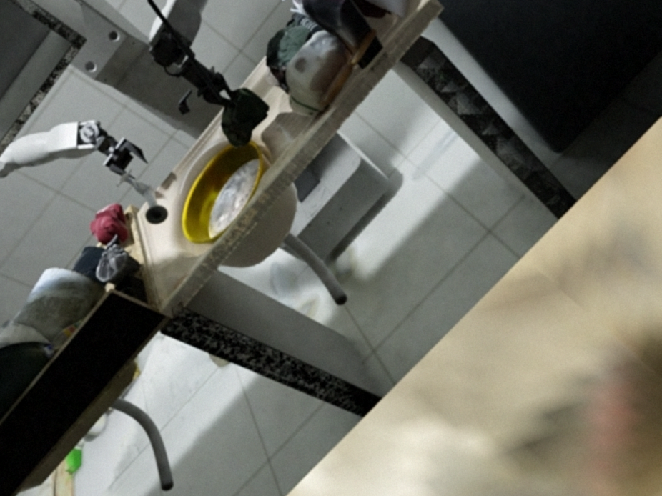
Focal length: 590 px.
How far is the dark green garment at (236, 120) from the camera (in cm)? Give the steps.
Physical span: about 13.5 cm
Endpoints: (225, 136), (256, 94)
Span in the image = sqrt((256 - 225)^2 + (136 - 94)^2) = 52 px
Depth = focal length * physical span / span in the image = 590 * 13.5 / 52 = 153.2 cm
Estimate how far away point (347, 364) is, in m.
2.029
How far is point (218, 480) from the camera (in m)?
2.373
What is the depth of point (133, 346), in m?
1.530
